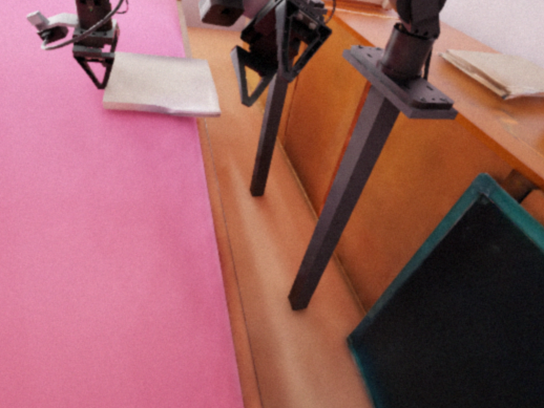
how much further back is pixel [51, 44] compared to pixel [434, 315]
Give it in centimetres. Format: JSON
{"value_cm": 13.8}
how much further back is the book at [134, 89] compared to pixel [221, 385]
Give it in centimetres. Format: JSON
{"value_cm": 32.3}
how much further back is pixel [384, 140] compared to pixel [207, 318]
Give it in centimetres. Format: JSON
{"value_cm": 19.0}
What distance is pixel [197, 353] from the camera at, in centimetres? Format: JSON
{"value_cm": 36.5}
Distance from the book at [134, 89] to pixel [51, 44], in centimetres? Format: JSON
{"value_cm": 31.3}
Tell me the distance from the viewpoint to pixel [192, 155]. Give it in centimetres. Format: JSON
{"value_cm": 61.1}
